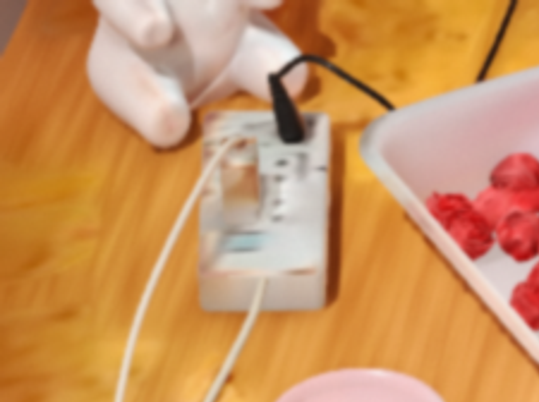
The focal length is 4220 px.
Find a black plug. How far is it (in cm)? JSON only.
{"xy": [293, 118], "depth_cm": 258.4}
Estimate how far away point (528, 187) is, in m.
2.56
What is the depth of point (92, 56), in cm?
265.5
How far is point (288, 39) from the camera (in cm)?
266.5
